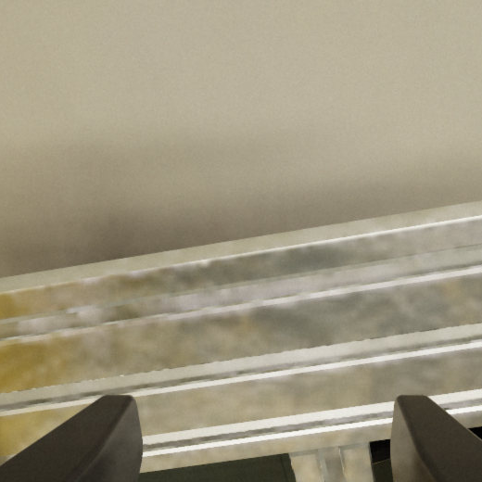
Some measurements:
Prompt: does the point at (208,267) fall within 59 millimetres of gripper tips
Reply YES or NO.
Response: NO.

Prompt: For alignment with the point at (171,400), would you move the gripper left or right?
Response: Left.

Prompt: What's the approach-axis offset to the point at (171,400) from the fingertips, in mm?
Response: 106 millimetres.

